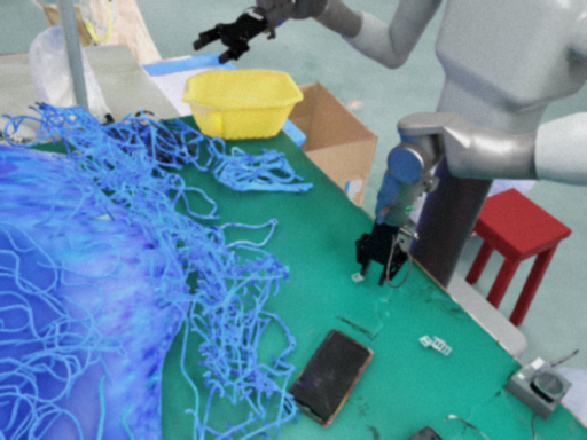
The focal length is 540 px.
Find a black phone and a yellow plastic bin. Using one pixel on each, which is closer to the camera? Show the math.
Black phone: pixel (317, 400), depth: about 81.4 cm
Yellow plastic bin: pixel (247, 91), depth: about 143.1 cm
Compare the depths: 81.4 < 143.1
Answer: black phone
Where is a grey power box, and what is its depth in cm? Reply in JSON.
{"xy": [549, 389], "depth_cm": 83.4}
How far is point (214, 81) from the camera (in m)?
1.389
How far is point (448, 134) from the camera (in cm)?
72.9
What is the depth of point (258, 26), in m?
1.126
